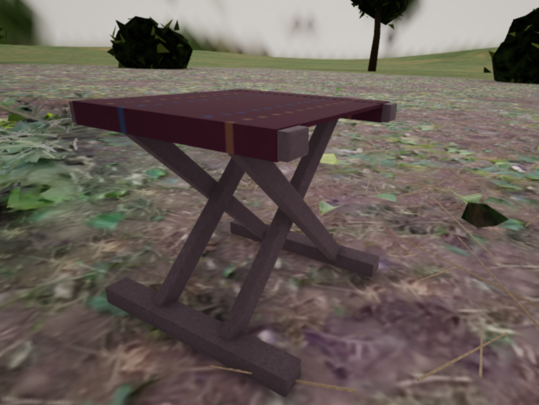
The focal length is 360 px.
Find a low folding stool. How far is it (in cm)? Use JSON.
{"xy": [165, 118], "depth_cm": 29.1}
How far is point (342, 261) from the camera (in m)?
0.52
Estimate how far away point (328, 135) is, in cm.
45.8
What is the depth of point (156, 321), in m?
0.39
